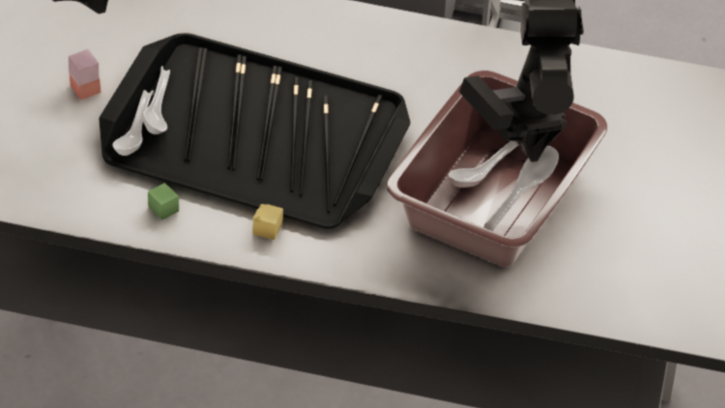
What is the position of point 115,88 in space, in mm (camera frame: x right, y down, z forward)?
(-370, -173, 4402)

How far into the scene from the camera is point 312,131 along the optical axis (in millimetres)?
4348

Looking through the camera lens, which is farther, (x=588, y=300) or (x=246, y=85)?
(x=246, y=85)

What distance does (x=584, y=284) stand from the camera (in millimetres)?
4163

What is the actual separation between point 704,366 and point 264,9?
931 millimetres

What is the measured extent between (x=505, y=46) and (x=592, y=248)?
431 mm

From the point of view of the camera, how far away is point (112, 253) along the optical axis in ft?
13.77

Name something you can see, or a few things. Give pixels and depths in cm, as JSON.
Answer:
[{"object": "black tray", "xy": [345, 111], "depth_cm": 438.0}, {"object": "white spoon", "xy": [547, 159], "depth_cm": 422.3}, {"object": "green cube", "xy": [163, 193], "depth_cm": 421.0}, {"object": "yellow cube", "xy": [266, 218], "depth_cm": 418.3}]

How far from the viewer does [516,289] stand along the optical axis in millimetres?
4152

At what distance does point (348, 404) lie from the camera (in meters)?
4.95

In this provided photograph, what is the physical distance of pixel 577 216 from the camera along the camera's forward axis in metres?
4.25

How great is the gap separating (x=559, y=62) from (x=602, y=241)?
0.34 metres

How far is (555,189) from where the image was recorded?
4.29 metres

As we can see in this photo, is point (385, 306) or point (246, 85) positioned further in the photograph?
point (246, 85)

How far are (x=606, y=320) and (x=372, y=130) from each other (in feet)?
1.60

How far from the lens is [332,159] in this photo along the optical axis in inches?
169.73

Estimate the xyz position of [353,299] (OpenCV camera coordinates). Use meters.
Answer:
(-0.013, 0.134, 4.148)

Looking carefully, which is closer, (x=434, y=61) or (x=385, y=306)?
(x=385, y=306)
